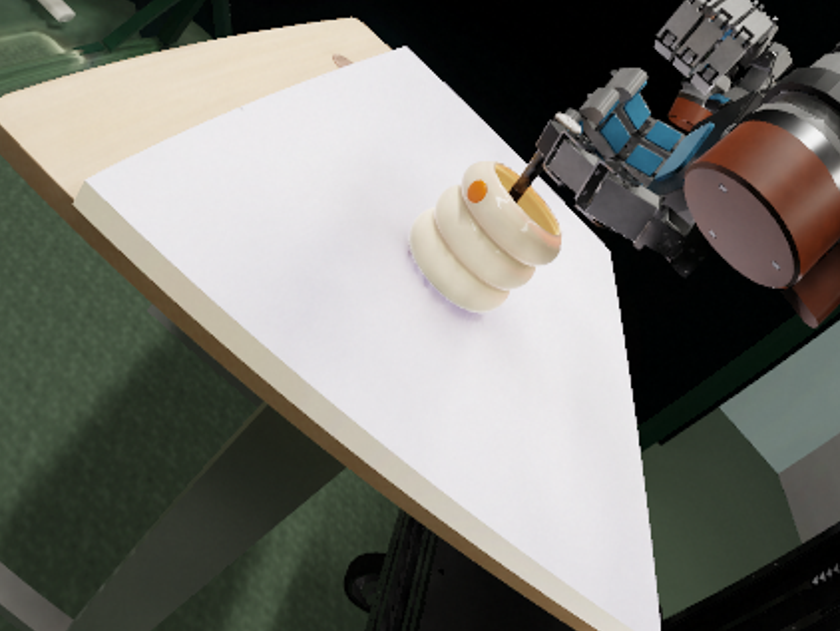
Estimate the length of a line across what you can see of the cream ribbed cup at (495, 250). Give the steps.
Real span ≈ 10.1 cm
Edge pixels: (441, 192), (525, 282)
Span in the image = √((525 - 441)² + (282 - 192)²) = 123 px
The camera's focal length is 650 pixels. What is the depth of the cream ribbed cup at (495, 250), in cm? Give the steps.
Depth = focal length × real span / span in the image = 650 × 10.1 / 123 = 53.4 cm
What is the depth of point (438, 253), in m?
0.515
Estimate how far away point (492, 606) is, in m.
0.866
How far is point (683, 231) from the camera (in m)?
0.446
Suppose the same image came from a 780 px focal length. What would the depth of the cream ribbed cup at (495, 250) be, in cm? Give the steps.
Depth = focal length × real span / span in the image = 780 × 10.1 / 123 = 64.0 cm
